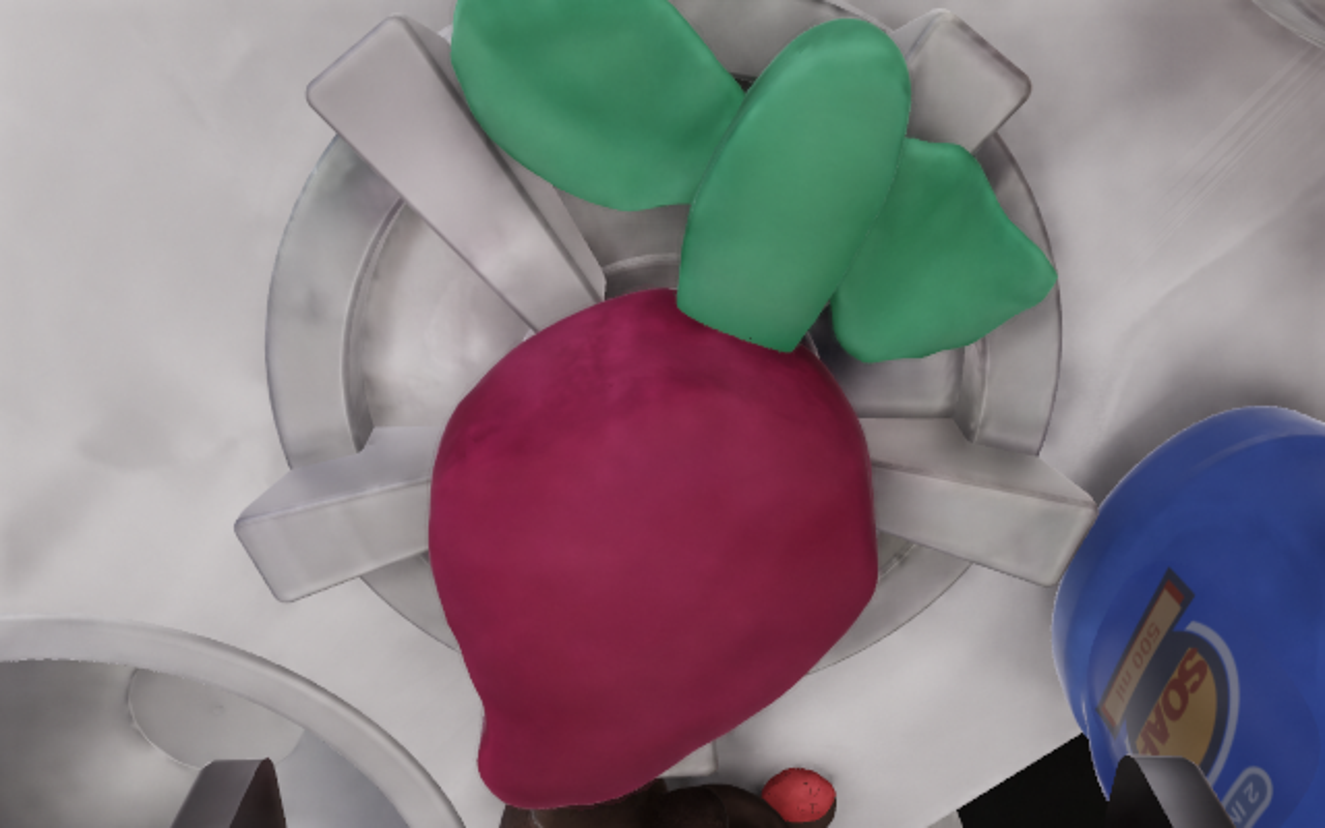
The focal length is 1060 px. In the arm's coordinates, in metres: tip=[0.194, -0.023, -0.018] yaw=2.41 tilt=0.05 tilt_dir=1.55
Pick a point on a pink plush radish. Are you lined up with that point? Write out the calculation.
Pink plush radish: at (686, 582)
Spot straight below the gripper: (688, 653)
Offset right in the picture ≈ 0.000 m
Offset up in the picture ≈ 0.012 m
Picture right, in the arm's axes = (cos(yaw), sin(yaw)) = (cos(2.41), sin(2.41)) = (-0.744, 0.668)
Picture up, in the arm's axes = (-sin(yaw), cos(yaw)) = (-0.668, -0.744)
Move = offset right × picture right + offset up × picture up = 0.000 × (-0.744, 0.668) + 0.012 × (-0.668, -0.744) = (-0.008, -0.009) m
Goal = tip + move = (0.194, -0.023) + (-0.008, -0.009) = (0.186, -0.032) m
Distance to move = √((-0.008)² + (-0.009)²) = 0.012 m
Lined up (within 0.02 m)? 0.012 < 0.02, so yes
